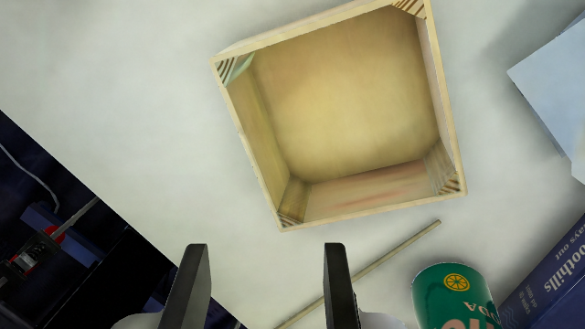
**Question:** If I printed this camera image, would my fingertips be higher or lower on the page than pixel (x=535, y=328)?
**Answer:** higher

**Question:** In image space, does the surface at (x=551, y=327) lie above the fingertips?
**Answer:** no

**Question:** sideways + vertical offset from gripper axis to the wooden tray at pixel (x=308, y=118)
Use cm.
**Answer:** right: 2.1 and down: 1.7

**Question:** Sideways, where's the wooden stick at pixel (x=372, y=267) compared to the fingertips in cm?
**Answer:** right: 8.0

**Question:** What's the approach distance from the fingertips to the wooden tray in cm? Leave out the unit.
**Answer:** 19.1

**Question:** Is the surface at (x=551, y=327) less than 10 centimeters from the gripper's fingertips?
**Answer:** no

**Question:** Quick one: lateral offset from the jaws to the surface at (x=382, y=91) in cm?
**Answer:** right: 7.4

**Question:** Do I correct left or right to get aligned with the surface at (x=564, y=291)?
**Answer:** right

